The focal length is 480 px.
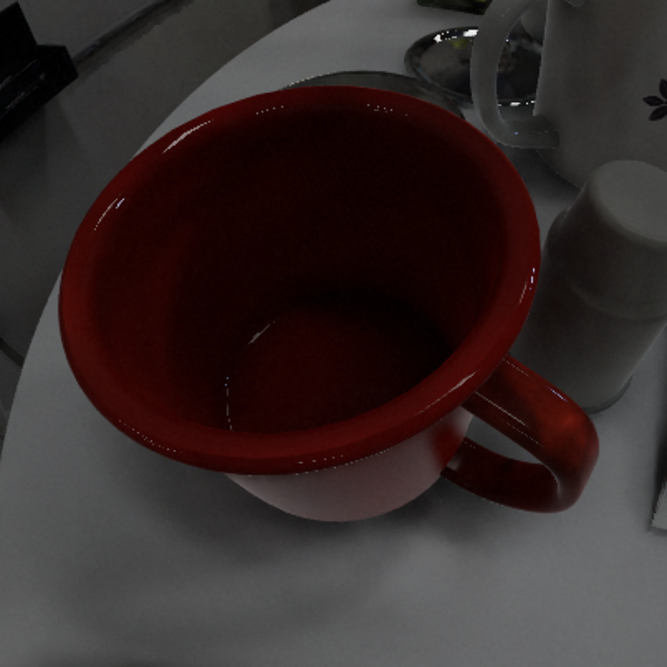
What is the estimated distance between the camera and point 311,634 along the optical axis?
115 millimetres

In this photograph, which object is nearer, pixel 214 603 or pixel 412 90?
pixel 214 603

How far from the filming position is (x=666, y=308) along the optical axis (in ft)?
0.30

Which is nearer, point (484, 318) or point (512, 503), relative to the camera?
point (484, 318)

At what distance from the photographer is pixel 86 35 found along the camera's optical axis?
2.381ft

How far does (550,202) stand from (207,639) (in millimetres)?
198

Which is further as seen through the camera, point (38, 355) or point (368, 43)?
point (368, 43)

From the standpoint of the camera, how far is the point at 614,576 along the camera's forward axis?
0.11 meters

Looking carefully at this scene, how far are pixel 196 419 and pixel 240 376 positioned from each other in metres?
0.04

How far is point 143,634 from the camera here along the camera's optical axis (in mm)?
118

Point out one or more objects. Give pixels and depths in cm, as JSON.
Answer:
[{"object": "red mug", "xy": [204, 288], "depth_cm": 13.3}, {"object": "white mug", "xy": [651, 2], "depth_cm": 10.1}]

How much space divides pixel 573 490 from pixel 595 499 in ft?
0.19

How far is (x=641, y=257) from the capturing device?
0.08 m

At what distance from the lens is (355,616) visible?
11.7 cm

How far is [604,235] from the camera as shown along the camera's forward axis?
0.09 metres

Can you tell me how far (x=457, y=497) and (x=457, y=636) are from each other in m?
0.04

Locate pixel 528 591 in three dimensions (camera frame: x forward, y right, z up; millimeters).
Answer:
(113, 51, -72)

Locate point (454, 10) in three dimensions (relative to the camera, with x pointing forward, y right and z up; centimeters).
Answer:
(28.5, 8.7, 22.9)
